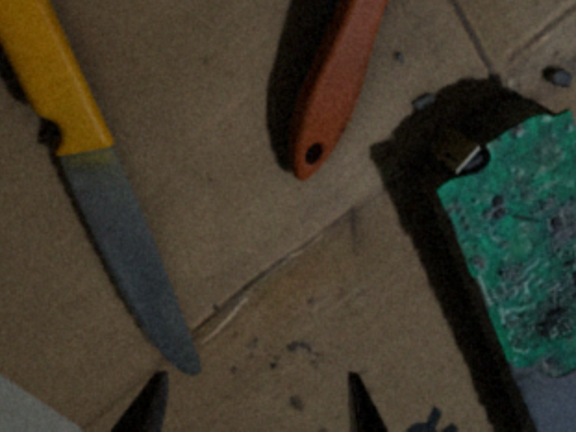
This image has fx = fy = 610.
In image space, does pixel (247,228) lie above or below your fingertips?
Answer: above
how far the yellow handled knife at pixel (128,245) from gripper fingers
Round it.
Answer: approximately 14 centimetres
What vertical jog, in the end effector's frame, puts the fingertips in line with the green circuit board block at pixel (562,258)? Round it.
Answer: down 6 centimetres
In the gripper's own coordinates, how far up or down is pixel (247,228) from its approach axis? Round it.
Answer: down 4 centimetres
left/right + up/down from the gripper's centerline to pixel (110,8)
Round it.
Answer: left 6 centimetres and up 6 centimetres
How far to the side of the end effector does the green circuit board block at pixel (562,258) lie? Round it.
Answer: right 14 centimetres
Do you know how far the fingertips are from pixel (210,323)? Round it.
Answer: approximately 16 centimetres
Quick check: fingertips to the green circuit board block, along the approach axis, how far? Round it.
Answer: approximately 15 centimetres
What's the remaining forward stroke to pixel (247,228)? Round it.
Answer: approximately 13 centimetres
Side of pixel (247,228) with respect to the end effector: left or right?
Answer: left
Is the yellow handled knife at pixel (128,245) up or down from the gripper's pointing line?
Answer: down
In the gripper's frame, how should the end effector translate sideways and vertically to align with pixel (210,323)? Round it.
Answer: left 3 centimetres and down 9 centimetres
